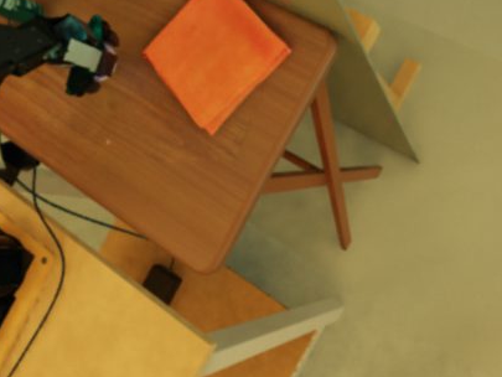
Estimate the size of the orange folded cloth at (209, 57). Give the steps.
Physical size ≈ 14.4 cm
Edge pixels: (174, 95), (252, 12)
Size in the image = √((252 − 174)² + (95 − 12)²) = 114 px
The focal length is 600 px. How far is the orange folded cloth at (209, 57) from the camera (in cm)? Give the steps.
Depth = focal length × physical size ÷ size in the image = 600 × 14.4 ÷ 114 = 75.8 cm
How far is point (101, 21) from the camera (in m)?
0.710
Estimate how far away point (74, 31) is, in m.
0.631
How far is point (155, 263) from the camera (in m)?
1.389
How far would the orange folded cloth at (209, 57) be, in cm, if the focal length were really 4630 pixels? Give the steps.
Depth = focal length × physical size ÷ size in the image = 4630 × 14.4 ÷ 114 = 584.8 cm
